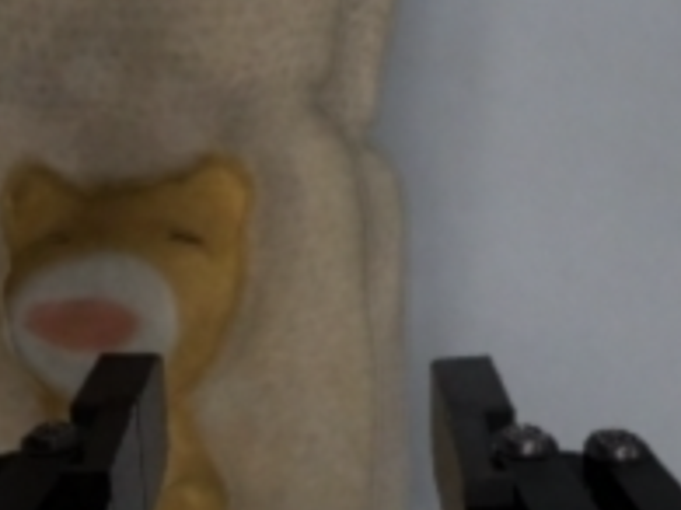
Question: What distance is the surface at x=658, y=277 from the camera at? Give it in inches.
Answer: 7.6 inches

Question: What distance is the surface at x=570, y=183 from the camera at? Give it in inches.
Answer: 7.6 inches

Question: What distance is the surface at x=417, y=162 from the camera at? Give it in inches.
Answer: 7.7 inches

